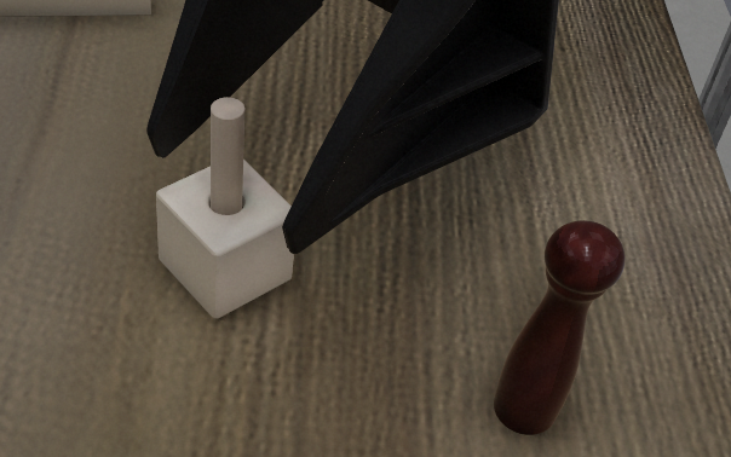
the dark red wooden peg @ (542, 387) further than 60 centimetres from cam
Yes or no? no
Of the wooden dowel @ (222, 132) and the spot at (505, 155), which one is farther from the camera? the spot at (505, 155)
Judge whether the spot at (360, 363) lies more than 50 centimetres away from the camera. Yes or no? no
What distance separates the spot at (101, 129) from the camera? Use cm. 36.7 centimetres
Which one is closer to the lens, the spot at (97, 168) or the spot at (461, 449), in this image? the spot at (461, 449)
For this image, determine the depth of the spot at (513, 329). Use cm. 32.6 centimetres
I'd like the distance from the camera to the spot at (170, 358). Use cm. 30.5 centimetres
